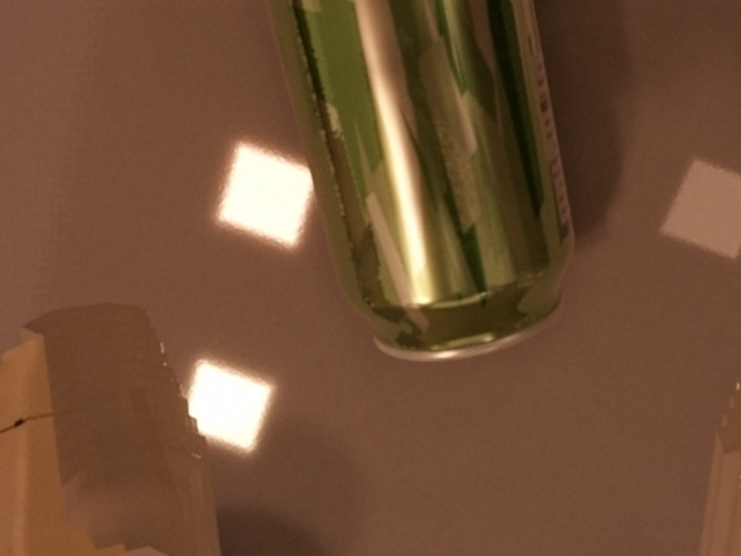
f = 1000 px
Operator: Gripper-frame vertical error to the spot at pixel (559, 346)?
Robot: Down 65 millimeters
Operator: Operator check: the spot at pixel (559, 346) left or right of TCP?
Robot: Right
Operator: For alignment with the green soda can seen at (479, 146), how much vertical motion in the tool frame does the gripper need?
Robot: Up 18 millimeters
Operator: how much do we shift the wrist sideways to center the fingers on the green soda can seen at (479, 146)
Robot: Right 6 millimeters
